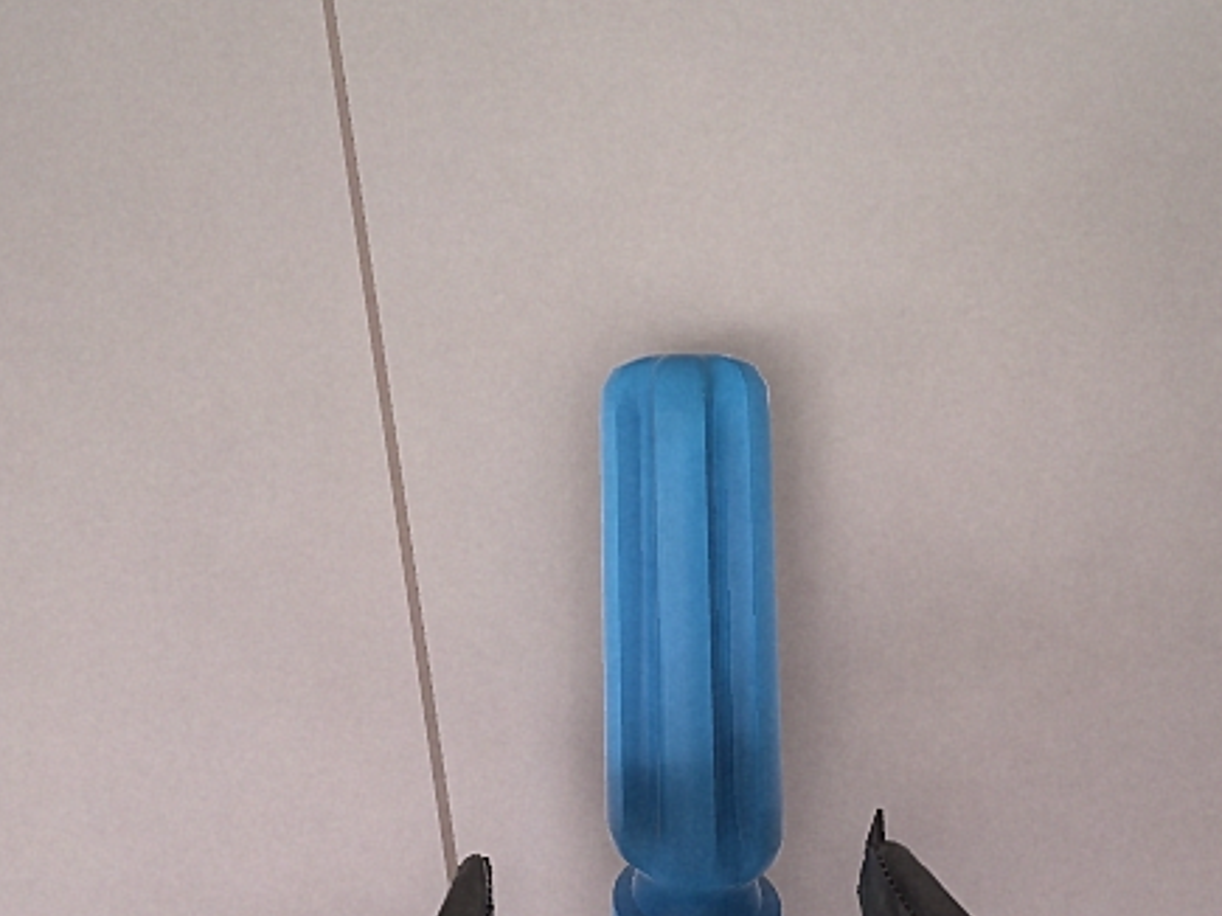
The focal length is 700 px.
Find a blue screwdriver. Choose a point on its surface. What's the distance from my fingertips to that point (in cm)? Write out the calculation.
Where the fingertips would meet: pixel (680, 878), depth ≈ 8.9 cm
Blue screwdriver: pixel (681, 684), depth ≈ 9.0 cm
Ahead = object depth − fingertip depth = 9.0 − 8.9 = 0.1 cm
Right of the fingertips ≈ 0.0 cm
Down from the fingertips ≈ -2.5 cm
Distance = √(ahead² + right² + down²) = √(0.1² + 0.0² + (-2.5)²) = 2.5 cm
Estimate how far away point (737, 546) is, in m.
0.094
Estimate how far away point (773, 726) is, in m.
0.094
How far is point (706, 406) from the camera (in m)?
0.093
